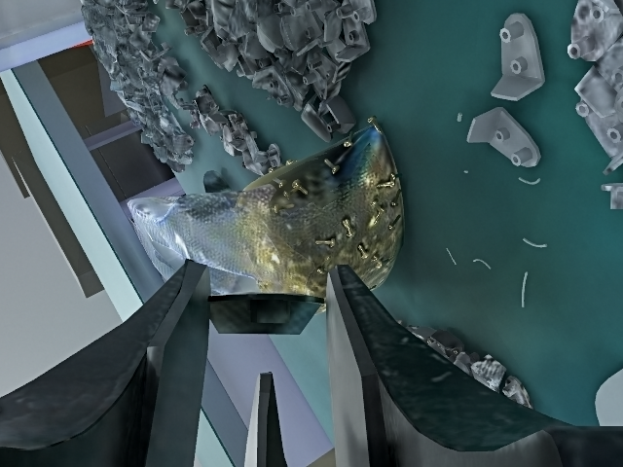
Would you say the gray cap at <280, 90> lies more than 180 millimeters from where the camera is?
yes

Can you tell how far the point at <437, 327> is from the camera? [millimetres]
388 millimeters

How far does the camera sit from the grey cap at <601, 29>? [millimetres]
200 millimeters

